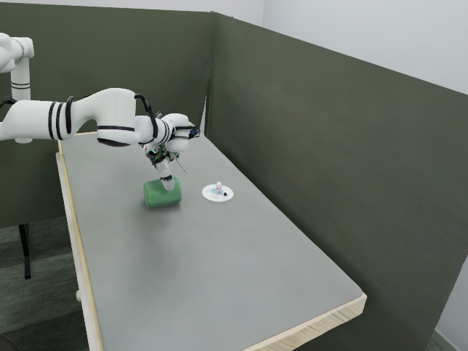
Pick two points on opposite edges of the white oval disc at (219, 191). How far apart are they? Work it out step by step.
Actual size ≈ 10.5 cm
Endpoints: (202, 191), (232, 191)
Size in pixels = 232 - 202 = 30 px
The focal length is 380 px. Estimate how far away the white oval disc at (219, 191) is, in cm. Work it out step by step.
Depth = focal length * actual size / size in pixels = 380 * 10.5 / 30 = 133.0 cm
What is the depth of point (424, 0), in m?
1.63
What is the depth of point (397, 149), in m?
1.03
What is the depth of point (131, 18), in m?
1.74
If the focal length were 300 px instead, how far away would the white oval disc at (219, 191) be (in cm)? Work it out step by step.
Depth = focal length * actual size / size in pixels = 300 * 10.5 / 30 = 105.0 cm
